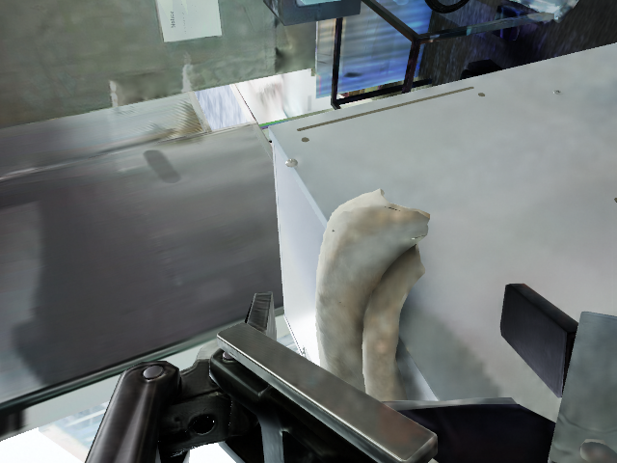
Is the towel seen at (365, 323) farther from the camera than the spot at (343, 385), or is it the other way around? Answer: the towel seen at (365, 323)
Answer this for the image: the spot at (547, 251) closer to the camera than the spot at (371, 302)? Answer yes or no. Answer: no
What is the depth value of the spot at (438, 369)? Give it in centimeters. Answer: about 18.4 cm
Between the spot at (332, 382) and the spot at (602, 158), which is further from where the shot was taken? Answer: the spot at (602, 158)
